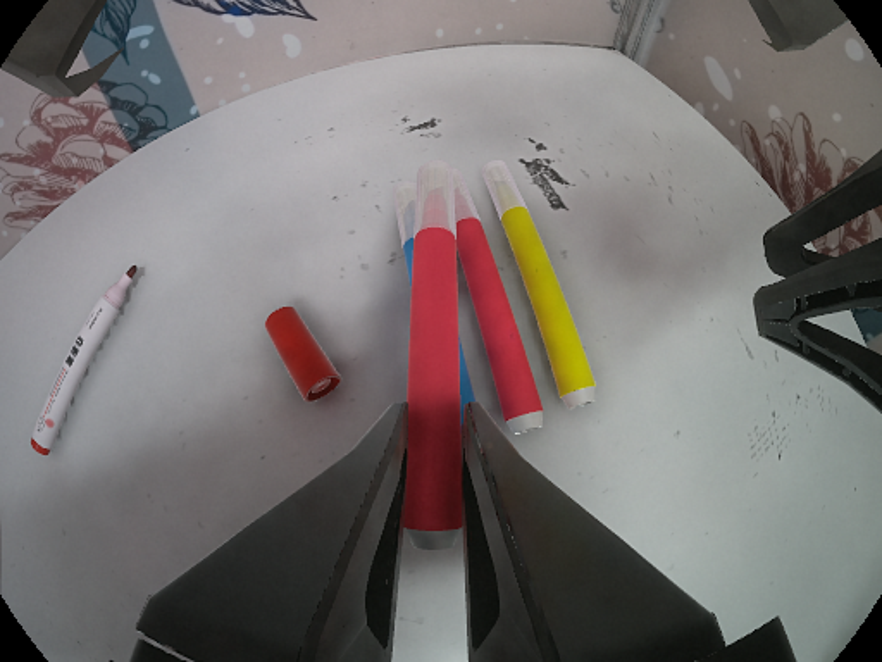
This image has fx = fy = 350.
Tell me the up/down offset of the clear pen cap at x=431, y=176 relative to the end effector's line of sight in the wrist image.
6.0 cm up
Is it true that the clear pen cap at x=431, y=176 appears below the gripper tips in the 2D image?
No
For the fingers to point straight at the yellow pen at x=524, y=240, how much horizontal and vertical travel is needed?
4.0 cm right / 3.1 cm up
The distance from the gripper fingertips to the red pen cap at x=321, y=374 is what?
5.1 cm
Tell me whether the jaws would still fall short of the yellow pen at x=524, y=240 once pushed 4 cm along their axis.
Yes
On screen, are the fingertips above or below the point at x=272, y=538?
Above
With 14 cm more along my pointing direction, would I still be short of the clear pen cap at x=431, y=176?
No
